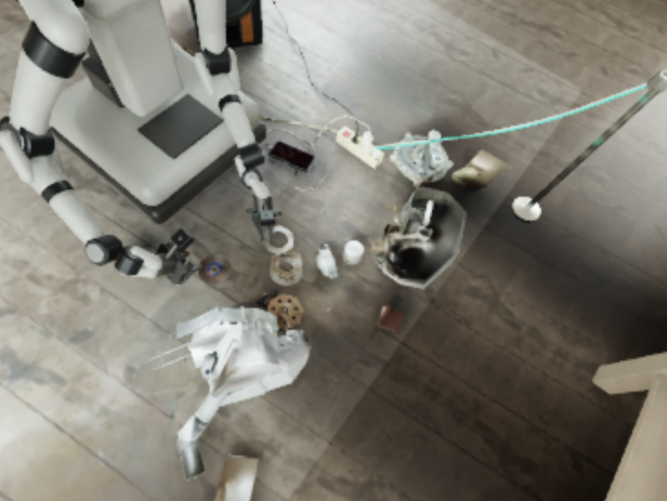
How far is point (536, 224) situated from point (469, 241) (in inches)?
10.64

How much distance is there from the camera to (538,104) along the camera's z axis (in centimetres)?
166.9

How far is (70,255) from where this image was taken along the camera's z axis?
1.109m

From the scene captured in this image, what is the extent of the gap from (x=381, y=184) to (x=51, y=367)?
1.147 m

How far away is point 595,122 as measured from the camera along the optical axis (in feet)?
5.456

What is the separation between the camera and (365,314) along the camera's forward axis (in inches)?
45.29

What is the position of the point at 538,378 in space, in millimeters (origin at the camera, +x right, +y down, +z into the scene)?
(607, 391, 1132)

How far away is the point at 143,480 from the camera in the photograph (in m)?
0.872

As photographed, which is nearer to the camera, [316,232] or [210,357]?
[210,357]

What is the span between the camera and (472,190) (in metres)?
1.401

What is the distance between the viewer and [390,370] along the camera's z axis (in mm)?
1082

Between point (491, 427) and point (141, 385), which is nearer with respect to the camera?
point (141, 385)

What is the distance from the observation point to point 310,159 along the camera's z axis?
4.484 feet

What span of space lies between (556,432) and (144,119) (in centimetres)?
148.9

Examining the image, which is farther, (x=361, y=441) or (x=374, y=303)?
(x=374, y=303)

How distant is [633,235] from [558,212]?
276 millimetres

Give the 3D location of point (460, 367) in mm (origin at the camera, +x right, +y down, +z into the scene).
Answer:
(371, 355, 1115)
